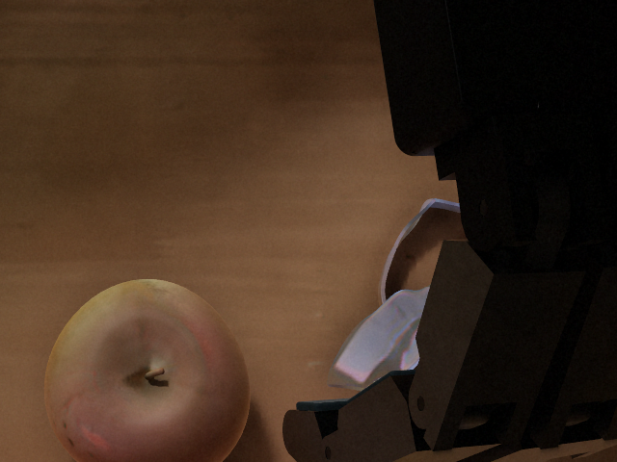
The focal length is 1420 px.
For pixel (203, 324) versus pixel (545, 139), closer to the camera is pixel (545, 139).
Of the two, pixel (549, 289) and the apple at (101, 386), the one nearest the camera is pixel (549, 289).
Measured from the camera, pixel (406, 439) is 37.4 cm away.
